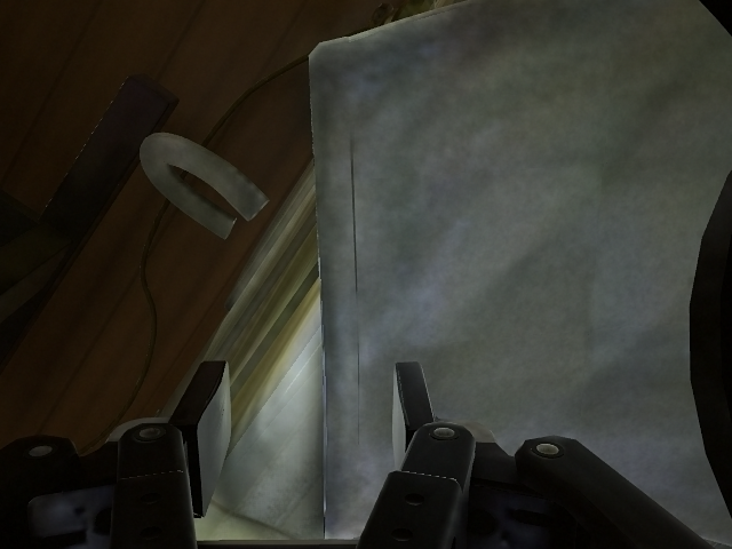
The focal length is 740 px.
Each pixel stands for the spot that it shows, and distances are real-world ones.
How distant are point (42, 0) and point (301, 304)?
3.279 ft

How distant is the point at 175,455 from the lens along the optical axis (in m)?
0.13

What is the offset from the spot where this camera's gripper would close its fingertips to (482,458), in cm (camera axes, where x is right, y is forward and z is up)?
(3.6, -4.5, -0.5)

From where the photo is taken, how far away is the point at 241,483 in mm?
242

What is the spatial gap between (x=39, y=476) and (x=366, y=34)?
0.13 metres

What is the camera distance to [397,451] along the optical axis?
16.8 centimetres

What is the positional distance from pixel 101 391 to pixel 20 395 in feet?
0.46

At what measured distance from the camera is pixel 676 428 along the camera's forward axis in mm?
241

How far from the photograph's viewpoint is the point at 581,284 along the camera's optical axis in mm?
219

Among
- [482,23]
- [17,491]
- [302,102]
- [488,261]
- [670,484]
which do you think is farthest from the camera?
[302,102]

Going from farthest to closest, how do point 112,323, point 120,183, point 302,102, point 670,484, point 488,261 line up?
point 112,323, point 302,102, point 120,183, point 670,484, point 488,261

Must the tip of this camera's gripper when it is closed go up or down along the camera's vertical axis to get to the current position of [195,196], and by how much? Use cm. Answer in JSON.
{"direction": "up", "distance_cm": 5.3}

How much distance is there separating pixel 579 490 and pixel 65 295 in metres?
1.20

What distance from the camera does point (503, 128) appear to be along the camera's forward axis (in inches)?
7.87

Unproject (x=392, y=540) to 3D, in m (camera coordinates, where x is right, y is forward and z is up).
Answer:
(0.004, 0.102, -0.037)

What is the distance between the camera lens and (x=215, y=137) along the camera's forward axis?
112.6 cm

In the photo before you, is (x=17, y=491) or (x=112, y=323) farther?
(x=112, y=323)

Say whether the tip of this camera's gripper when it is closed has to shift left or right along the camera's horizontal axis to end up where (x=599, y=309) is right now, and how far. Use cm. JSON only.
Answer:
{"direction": "right", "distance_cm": 8.4}

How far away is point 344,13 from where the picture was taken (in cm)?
107.3

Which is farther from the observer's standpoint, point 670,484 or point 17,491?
point 670,484

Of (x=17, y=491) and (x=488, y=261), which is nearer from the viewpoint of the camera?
(x=17, y=491)

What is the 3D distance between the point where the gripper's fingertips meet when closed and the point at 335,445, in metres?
0.05

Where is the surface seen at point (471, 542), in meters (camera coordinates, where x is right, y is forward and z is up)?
(0.020, 0.138, -0.050)

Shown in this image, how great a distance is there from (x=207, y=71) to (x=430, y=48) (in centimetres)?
97.1

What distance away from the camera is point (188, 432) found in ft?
0.48

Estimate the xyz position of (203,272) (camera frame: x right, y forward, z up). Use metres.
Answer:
(-0.264, 1.190, 0.003)

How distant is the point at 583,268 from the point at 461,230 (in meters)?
0.04
